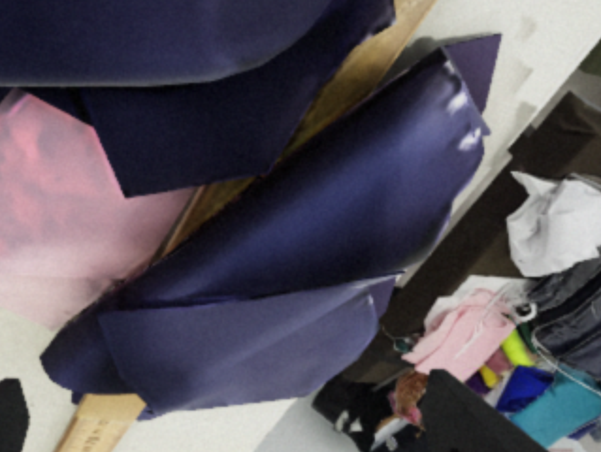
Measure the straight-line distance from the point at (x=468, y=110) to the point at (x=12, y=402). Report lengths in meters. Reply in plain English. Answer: Going straight from the point at (x=468, y=110) to the point at (x=12, y=402) covers 0.128 metres.
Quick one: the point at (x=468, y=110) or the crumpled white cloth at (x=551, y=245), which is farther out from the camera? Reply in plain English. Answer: For the crumpled white cloth at (x=551, y=245) versus the point at (x=468, y=110), the deeper object is the crumpled white cloth at (x=551, y=245).
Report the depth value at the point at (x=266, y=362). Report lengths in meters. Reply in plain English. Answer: The point at (x=266, y=362) is at a depth of 0.197 metres.
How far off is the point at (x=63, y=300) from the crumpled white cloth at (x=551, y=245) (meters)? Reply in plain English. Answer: Straight-line distance, the crumpled white cloth at (x=551, y=245) to the point at (x=63, y=300): 1.005 metres.
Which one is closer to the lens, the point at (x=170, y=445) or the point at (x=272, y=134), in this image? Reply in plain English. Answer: Checking the point at (x=170, y=445) against the point at (x=272, y=134), the one with less depth is the point at (x=272, y=134).
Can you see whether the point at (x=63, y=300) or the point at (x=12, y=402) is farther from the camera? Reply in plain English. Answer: Between the point at (x=63, y=300) and the point at (x=12, y=402), the more distant from the lens is the point at (x=63, y=300).
